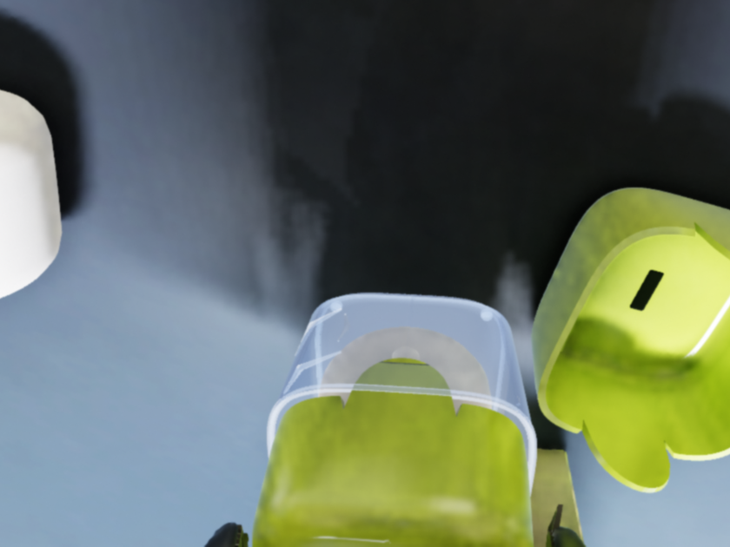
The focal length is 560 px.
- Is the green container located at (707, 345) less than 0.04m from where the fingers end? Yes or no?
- No
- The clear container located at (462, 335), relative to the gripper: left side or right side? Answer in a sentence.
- Measured against the claw, the clear container located at (462, 335) lies right.
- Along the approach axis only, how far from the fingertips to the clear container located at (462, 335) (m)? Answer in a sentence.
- The forward distance from the fingertips along the tool axis to the clear container located at (462, 335) is 0.023m.
